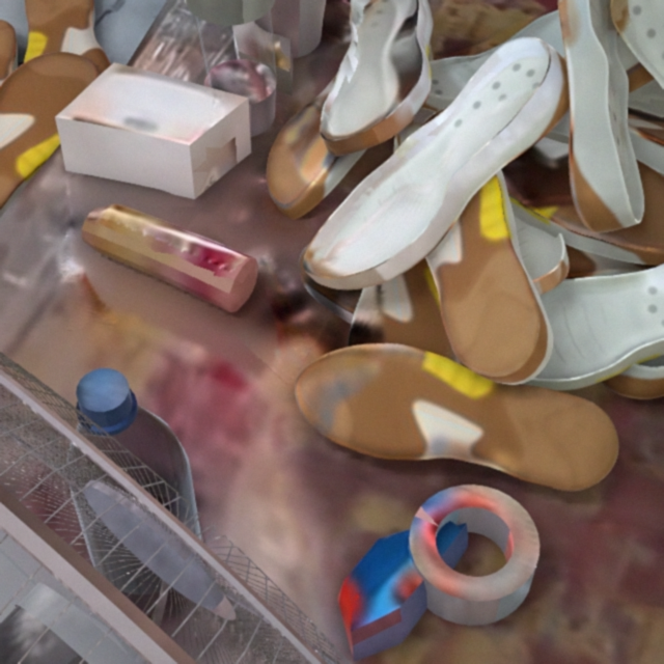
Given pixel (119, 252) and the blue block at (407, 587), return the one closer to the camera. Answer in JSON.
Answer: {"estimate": "blue block at (407, 587)"}
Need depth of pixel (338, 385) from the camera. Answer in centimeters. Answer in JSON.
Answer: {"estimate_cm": 107.4}
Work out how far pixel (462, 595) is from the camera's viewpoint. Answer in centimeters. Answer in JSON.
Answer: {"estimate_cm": 96.9}
